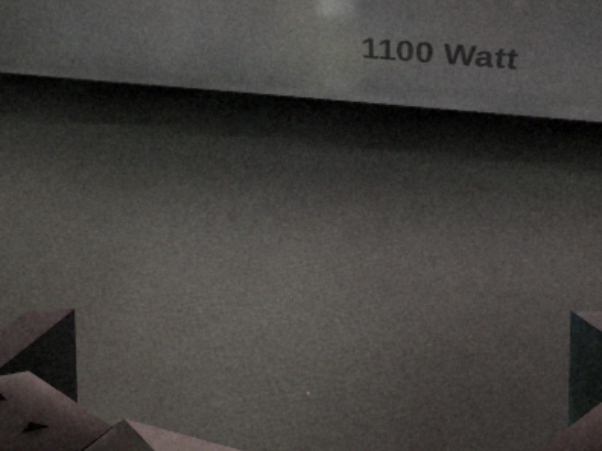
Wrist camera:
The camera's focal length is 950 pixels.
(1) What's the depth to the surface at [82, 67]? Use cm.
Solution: about 37.2 cm
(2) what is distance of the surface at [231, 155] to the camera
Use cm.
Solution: about 37.6 cm
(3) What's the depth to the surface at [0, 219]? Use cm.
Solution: about 36.0 cm
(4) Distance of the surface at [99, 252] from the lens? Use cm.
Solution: about 34.5 cm
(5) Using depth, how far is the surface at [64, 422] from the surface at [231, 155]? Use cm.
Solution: about 30.7 cm
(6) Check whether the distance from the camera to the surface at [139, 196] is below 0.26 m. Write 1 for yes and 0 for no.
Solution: 0
